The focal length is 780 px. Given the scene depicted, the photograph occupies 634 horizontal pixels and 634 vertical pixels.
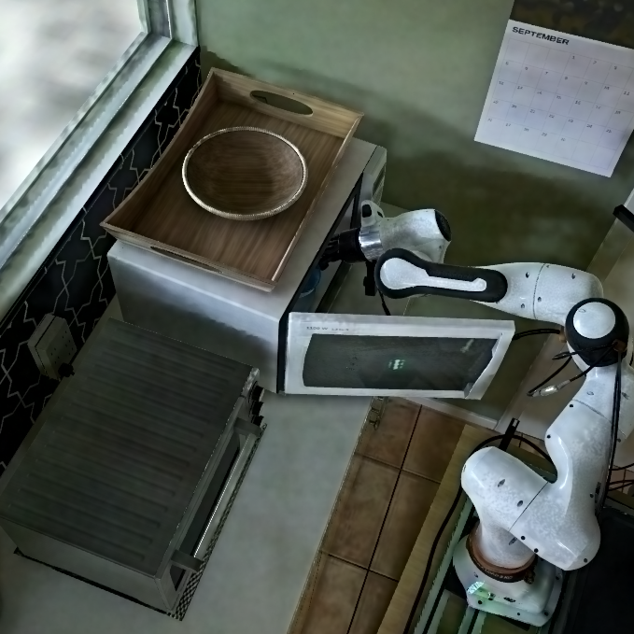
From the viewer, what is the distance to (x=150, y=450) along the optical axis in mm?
1342

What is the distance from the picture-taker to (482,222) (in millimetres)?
1973

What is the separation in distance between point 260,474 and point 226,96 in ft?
2.75

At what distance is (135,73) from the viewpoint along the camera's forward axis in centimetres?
176.4

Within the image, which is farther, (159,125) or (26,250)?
(159,125)

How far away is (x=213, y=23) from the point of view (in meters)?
1.77

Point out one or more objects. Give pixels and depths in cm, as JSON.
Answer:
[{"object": "round container", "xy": [258, 157], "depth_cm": 163.9}, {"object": "toaster oven", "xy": [156, 463], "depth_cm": 133.1}]

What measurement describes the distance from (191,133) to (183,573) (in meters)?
0.91

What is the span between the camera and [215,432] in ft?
4.49

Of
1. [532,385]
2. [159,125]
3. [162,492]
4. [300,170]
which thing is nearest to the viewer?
[162,492]

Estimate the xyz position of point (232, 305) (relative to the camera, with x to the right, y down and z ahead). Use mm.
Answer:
(-161, -21, 1473)

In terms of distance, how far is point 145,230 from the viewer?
154.1cm

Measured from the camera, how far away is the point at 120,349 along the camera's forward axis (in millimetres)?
1451

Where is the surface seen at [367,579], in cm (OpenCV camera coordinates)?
(15.6, 81.2, 241.6)

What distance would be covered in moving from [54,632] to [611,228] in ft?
4.80

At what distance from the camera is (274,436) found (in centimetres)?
165.1

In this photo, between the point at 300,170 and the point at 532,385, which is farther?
the point at 532,385

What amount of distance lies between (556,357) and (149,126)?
38.98 inches
